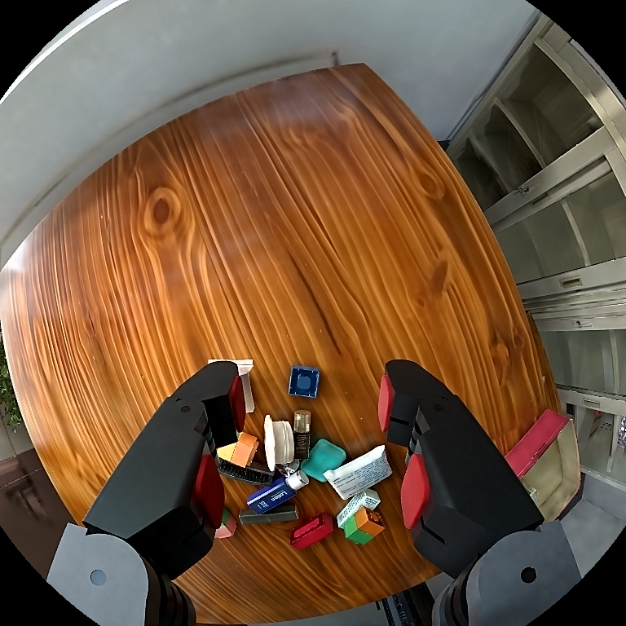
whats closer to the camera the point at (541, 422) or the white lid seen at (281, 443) The white lid seen at (281, 443).
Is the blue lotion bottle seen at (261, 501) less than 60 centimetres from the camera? Yes.
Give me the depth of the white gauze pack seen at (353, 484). 27.3 centimetres.
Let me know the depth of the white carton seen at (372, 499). 27.4 centimetres.
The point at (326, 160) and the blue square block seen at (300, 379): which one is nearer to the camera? The blue square block seen at (300, 379).
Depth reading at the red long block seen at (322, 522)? 27.9 centimetres.
